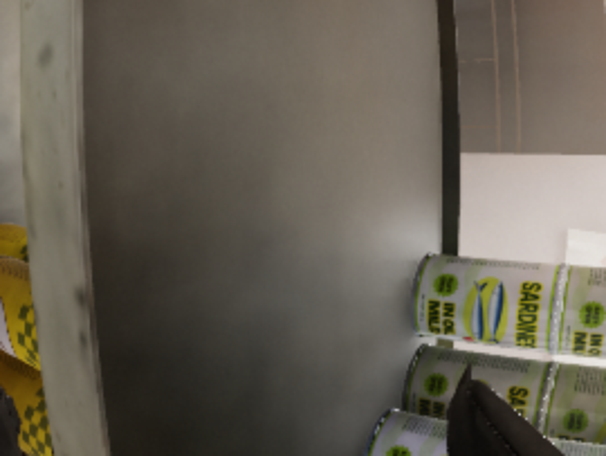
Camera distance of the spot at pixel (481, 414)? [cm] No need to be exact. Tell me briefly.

Close to 9 centimeters.

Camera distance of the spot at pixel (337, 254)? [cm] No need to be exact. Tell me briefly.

Close to 26 centimeters.

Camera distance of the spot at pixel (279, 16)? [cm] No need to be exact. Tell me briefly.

Close to 20 centimeters.

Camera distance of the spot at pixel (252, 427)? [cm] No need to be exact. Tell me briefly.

Close to 21 centimeters.

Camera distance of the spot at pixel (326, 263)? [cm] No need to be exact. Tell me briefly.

Close to 25 centimeters.

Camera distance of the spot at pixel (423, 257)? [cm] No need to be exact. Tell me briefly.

Close to 35 centimeters.

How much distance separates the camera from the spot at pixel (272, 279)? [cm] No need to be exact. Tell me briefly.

About 21 centimeters.

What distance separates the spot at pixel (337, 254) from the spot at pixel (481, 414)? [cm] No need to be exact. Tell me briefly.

Somewhere around 17 centimeters.

